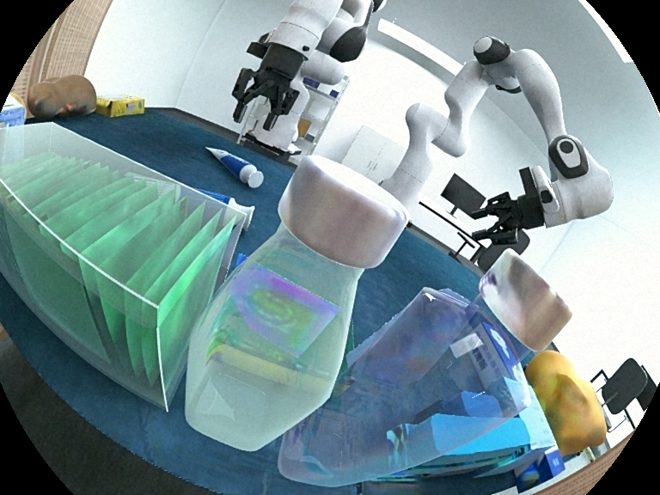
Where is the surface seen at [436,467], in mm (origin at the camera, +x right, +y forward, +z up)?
(62, 92, -128)

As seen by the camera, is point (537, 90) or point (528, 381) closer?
point (528, 381)

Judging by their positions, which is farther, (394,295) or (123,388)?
(394,295)

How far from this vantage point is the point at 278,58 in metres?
0.340

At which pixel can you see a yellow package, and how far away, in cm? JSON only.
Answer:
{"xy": [106, 102], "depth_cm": 36.2}

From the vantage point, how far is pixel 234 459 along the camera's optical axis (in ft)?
0.322

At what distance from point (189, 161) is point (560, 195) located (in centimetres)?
71.2

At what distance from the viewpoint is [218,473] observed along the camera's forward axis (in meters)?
0.086

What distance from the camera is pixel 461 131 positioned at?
25.72 inches

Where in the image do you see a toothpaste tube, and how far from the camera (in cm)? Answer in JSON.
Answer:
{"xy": [243, 173], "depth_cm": 41.5}

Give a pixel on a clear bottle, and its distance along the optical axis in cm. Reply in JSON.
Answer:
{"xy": [412, 407], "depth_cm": 5.3}

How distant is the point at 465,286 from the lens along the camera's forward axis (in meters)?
0.592

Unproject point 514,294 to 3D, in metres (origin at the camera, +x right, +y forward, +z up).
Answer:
(0.047, 0.049, -0.012)

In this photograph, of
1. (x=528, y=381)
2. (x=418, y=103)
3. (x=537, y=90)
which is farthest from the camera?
(x=418, y=103)

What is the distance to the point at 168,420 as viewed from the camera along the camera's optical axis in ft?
0.316

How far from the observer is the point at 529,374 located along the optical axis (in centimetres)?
26.2

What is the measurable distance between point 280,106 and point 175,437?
52.3 centimetres

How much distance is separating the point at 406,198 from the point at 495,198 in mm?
337

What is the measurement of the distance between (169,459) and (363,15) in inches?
29.69

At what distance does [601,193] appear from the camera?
0.239 meters
